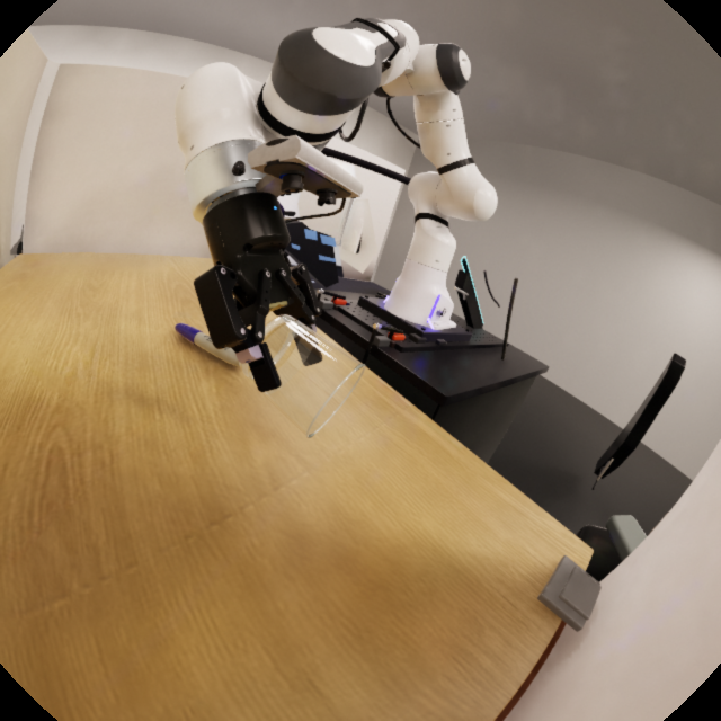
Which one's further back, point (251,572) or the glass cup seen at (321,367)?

the glass cup seen at (321,367)

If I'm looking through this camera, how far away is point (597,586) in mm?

194 mm

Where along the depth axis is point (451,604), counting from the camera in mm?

186 mm

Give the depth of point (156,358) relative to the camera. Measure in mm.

359 mm

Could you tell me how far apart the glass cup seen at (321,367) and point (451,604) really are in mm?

211 mm

